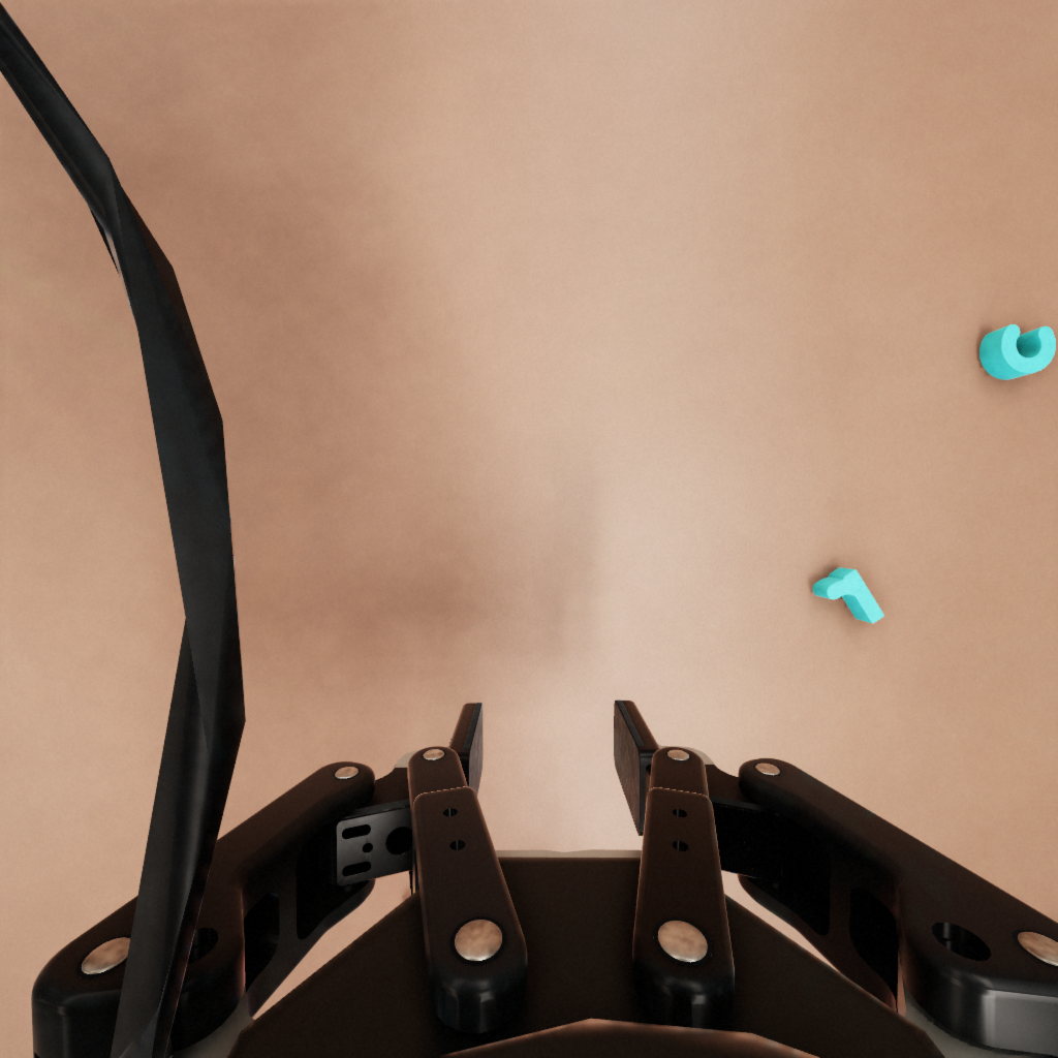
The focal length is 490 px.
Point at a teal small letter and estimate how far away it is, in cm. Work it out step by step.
Pixel: (868, 611)
Edges: (829, 573), (859, 619)
Apparent span = √((859 - 829)² + (619 - 573)²) = 55 px
Physical span ≈ 2.5 cm
Depth = focal length × physical span / apparent span = 490 × 2.5 / 55 = 22.3 cm
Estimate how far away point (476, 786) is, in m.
0.14
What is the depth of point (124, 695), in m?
0.22
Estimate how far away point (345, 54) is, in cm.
21.8
